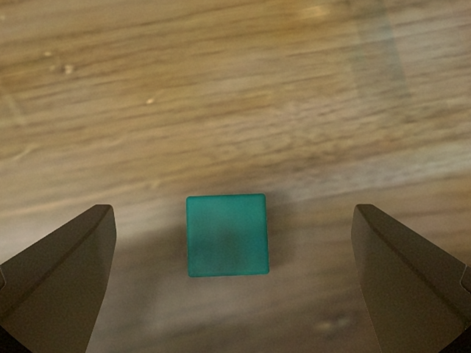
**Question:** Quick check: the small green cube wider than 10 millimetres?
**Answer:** yep

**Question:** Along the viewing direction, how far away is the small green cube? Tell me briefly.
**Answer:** That's 152 millimetres.

